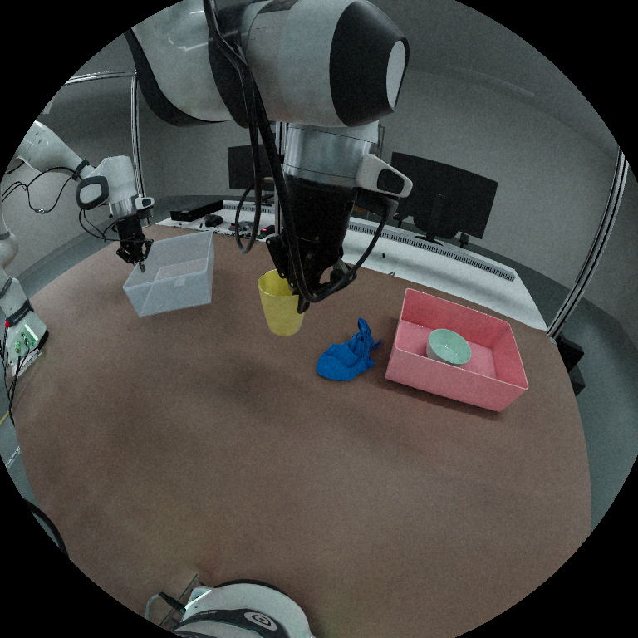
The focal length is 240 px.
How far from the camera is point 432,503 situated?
28.7cm

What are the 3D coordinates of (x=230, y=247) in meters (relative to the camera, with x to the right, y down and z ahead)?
(-0.390, -0.313, 0.973)

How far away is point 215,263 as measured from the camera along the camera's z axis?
85.5cm

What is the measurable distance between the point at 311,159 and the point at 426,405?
478 mm

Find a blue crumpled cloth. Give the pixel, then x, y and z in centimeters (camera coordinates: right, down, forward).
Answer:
(349, 366), at (6.4, 10.1, 49.5)

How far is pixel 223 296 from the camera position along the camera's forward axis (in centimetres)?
69.0

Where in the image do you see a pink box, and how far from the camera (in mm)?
(496, 349), 543 mm

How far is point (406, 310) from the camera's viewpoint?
2.069 ft

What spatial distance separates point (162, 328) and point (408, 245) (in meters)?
1.171

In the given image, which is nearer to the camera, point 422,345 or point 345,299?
point 422,345

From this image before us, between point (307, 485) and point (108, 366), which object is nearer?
point (307, 485)

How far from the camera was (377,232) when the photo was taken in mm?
244

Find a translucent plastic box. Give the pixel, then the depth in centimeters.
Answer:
(173, 264), 75.3 centimeters

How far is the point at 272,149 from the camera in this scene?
0.297 feet

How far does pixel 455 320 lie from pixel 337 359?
0.355 meters

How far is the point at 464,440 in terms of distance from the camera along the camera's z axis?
1.231 ft

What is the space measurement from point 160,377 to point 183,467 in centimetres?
22.1

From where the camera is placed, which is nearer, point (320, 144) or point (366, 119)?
point (366, 119)

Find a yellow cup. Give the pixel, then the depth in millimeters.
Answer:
(275,292), 384 millimeters

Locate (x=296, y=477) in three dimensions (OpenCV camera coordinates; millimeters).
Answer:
(-36, 257, 328)

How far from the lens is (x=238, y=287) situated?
0.736 metres
